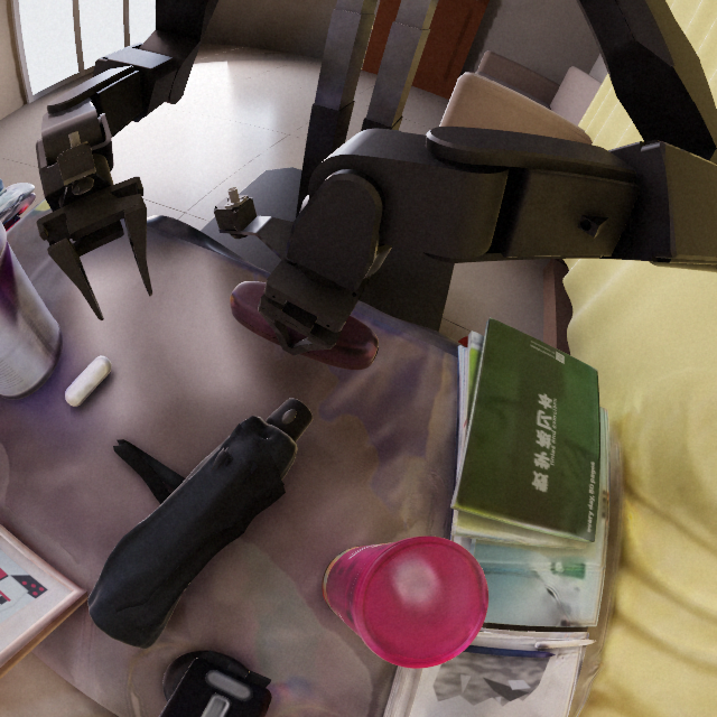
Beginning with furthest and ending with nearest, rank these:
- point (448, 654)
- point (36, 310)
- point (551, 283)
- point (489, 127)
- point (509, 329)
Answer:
point (551, 283)
point (489, 127)
point (509, 329)
point (36, 310)
point (448, 654)

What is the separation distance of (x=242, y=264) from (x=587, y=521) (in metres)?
0.547

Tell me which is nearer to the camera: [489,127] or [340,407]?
[340,407]

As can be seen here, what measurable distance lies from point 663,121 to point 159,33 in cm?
67.8

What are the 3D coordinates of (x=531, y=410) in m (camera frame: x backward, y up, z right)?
(-0.398, -0.062, 0.207)

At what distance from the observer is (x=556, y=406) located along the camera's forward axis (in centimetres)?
41.0

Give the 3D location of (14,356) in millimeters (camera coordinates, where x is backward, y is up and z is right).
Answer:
(-258, 2, -361)

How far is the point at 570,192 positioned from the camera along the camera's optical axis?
0.572 feet

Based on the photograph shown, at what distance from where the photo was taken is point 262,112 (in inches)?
66.84

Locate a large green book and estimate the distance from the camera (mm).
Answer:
(546,441), 380 mm

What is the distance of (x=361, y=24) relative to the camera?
1.250ft

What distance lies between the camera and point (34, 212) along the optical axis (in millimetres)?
440

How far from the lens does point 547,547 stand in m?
0.334

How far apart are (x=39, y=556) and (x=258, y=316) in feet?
1.140

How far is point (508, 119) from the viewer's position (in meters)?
1.072

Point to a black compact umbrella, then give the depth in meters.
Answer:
[233,487], 0.259 meters

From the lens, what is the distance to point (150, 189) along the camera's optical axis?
118.4 cm

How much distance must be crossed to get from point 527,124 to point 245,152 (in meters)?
1.205

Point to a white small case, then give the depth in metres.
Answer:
(92, 372), 0.324 metres

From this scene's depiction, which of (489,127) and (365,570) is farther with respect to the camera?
(489,127)
